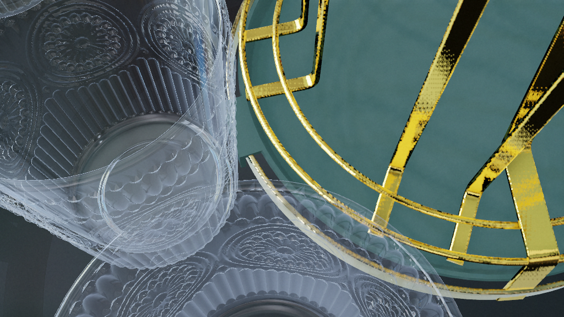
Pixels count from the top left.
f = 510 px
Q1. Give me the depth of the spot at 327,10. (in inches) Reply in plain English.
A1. I'd say 6.1 inches.

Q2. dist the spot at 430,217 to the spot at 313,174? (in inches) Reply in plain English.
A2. Roughly 1.9 inches.

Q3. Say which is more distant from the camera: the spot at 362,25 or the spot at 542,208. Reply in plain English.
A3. The spot at 362,25, it's more distant.

